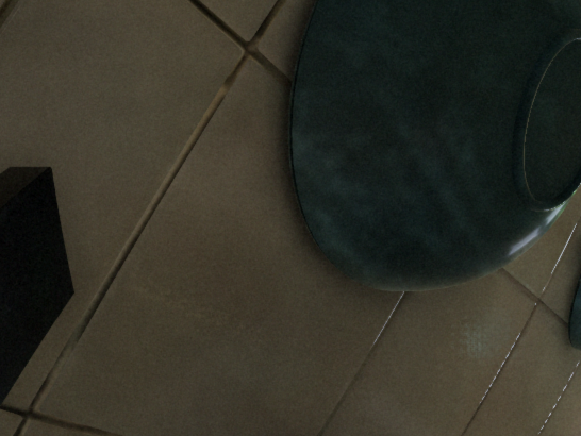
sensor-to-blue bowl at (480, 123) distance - 0.16m
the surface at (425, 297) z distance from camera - 0.24m
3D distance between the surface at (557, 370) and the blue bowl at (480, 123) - 0.27m
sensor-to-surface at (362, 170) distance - 0.16m
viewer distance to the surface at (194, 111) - 0.15m
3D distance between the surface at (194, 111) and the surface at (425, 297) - 0.13m
